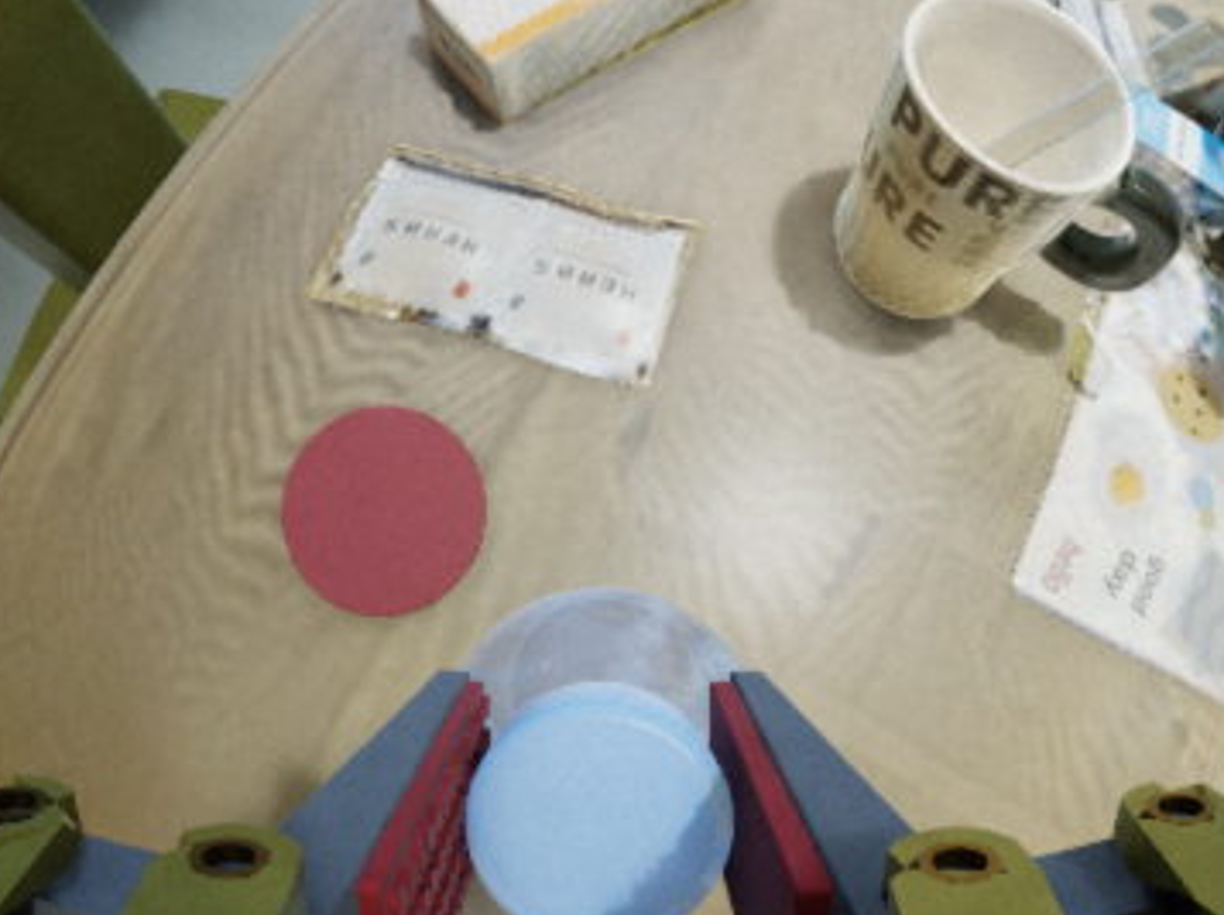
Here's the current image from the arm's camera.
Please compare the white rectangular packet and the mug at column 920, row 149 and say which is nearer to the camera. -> mug
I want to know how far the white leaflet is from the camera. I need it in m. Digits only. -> 0.322
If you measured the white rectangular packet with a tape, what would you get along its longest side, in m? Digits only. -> 0.156
